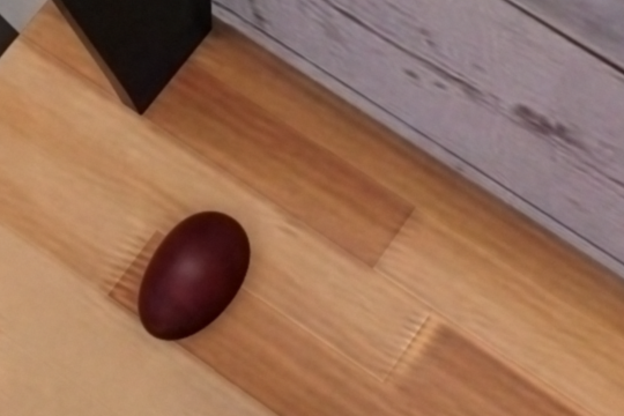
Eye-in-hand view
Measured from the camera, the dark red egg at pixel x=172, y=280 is 293 mm away.
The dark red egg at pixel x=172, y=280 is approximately 31 mm in width.
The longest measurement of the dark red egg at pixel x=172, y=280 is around 50 mm.
